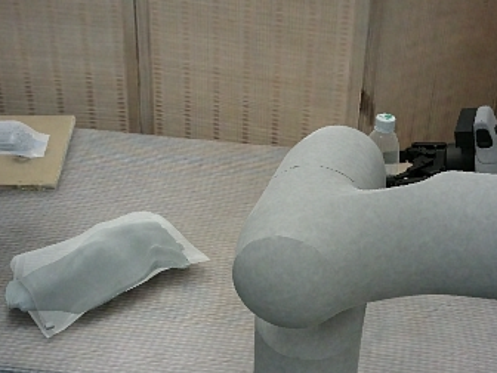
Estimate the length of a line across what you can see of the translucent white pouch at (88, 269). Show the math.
Actual size: about 23.6 cm
Endpoints: (32, 296), (175, 228)
Size in the image = sqrt((175 - 32)^2 + (296 - 228)^2) = 158 px
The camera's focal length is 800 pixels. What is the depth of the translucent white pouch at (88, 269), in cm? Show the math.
Distance = focal length * actual size / size in the image = 800 * 23.6 / 158 = 119.5 cm
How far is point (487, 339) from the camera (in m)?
1.16
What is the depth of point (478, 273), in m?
0.66
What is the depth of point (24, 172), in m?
1.46
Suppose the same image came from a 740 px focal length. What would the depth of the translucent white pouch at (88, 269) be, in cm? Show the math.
Distance = focal length * actual size / size in the image = 740 * 23.6 / 158 = 110.5 cm
